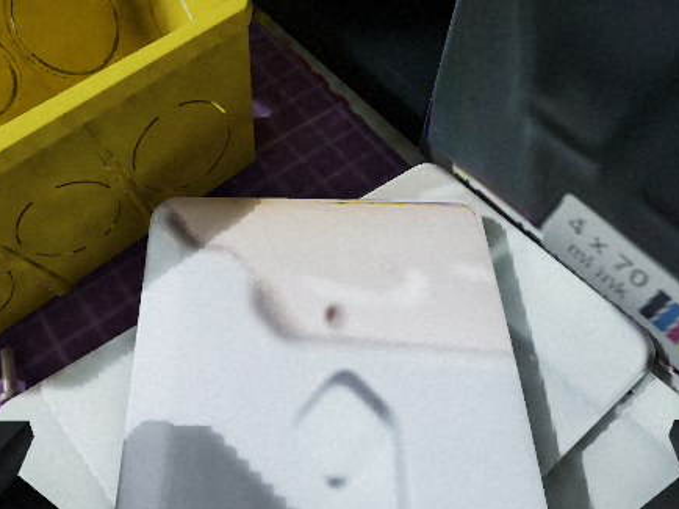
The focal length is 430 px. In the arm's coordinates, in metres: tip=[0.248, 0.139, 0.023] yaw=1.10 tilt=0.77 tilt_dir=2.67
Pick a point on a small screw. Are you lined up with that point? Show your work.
Small screw: pixel (5, 353)
Where the gripper would land, going straight down: (347, 405)
Offset right in the picture ≈ -0.078 m
Offset up in the picture ≈ 0.013 m
Picture right, in the arm's axes = (cos(yaw), sin(yaw)) = (cos(1.10), sin(1.10)) = (0.454, 0.891)
Picture up, in the arm's axes = (-sin(yaw), cos(yaw)) = (-0.891, 0.454)
Move = offset right × picture right + offset up × picture up = -0.078 × (0.454, 0.891) + 0.013 × (-0.891, 0.454) = (-0.047, -0.064) m
Goal = tip + move = (0.248, 0.139) + (-0.047, -0.064) = (0.201, 0.075) m
Length of the move = √((-0.047)² + (-0.064)²) = 0.079 m
Lined up (within 0.02 m)? 0.079 ≥ 0.02, so no
